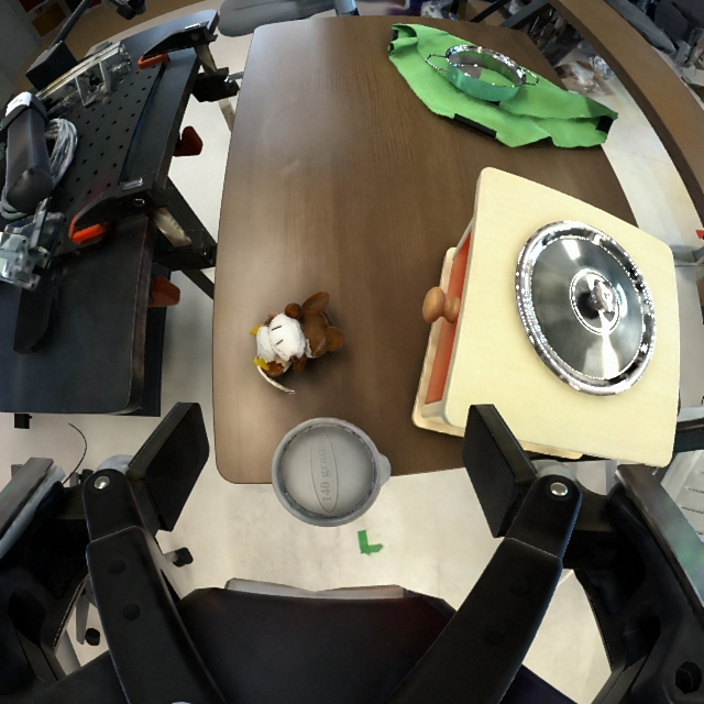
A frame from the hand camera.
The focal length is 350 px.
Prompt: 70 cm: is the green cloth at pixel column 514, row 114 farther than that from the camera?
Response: nope

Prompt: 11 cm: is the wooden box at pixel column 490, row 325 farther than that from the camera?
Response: yep

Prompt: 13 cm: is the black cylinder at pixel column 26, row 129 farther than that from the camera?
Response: yep

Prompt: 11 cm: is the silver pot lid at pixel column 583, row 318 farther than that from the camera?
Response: yep

